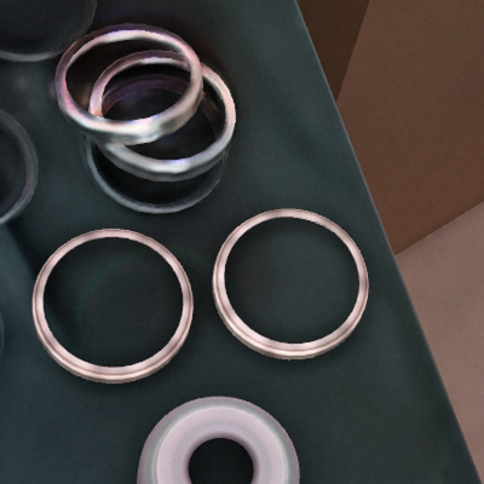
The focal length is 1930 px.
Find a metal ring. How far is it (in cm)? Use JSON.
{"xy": [111, 374], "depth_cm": 84.1}
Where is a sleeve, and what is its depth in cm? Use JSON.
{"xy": [271, 441], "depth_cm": 82.1}
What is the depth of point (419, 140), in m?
1.37
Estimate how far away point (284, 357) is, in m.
0.86
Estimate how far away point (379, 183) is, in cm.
140.2
